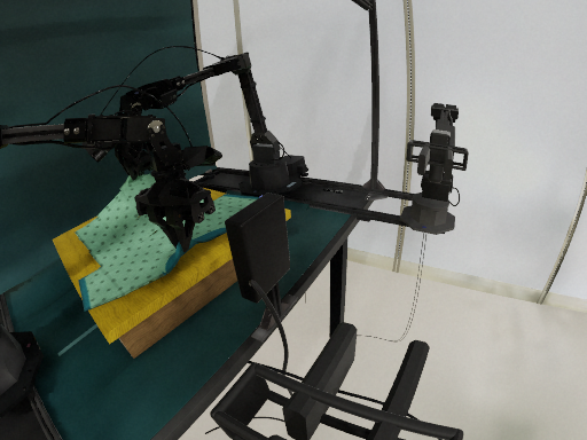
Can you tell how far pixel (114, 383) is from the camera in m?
0.353 m
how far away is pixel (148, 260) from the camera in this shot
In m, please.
0.488 m
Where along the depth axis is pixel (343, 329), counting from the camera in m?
0.154 m
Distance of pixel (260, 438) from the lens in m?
0.095 m
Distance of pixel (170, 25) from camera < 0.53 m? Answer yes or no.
No
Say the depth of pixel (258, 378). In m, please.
0.131 m
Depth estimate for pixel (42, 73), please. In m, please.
0.552 m
